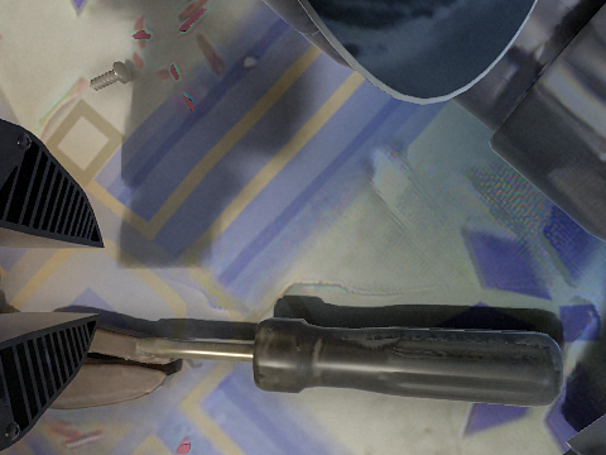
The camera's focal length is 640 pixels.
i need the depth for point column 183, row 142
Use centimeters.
It's roughly 23.0 centimeters from the lens.
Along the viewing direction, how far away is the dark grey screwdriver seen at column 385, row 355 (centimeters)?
Around 19.2 centimeters.
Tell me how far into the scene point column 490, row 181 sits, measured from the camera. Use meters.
I'd say 0.212 meters.
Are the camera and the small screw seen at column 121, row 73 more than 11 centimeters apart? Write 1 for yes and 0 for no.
1
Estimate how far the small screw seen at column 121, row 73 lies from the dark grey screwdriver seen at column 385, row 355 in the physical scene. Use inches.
roughly 5.3 inches
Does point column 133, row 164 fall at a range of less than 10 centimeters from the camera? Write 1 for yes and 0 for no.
0
